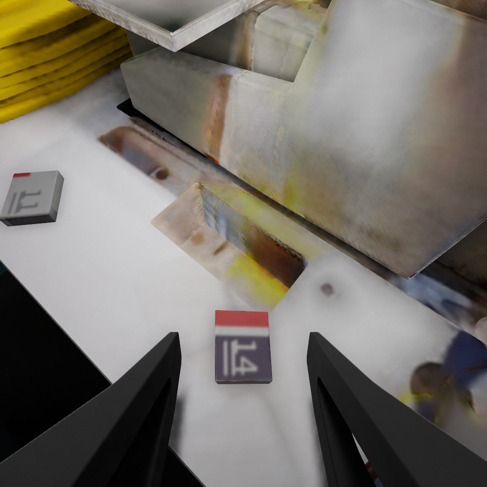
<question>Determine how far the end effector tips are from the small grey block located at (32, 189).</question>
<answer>Around 15.0 cm</answer>
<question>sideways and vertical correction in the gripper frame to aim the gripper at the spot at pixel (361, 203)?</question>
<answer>Right 5.1 cm, up 3.9 cm</answer>
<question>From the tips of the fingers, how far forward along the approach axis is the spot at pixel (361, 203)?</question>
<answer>Around 4.3 cm</answer>
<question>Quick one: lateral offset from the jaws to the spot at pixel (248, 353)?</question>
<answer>Right 0.2 cm</answer>
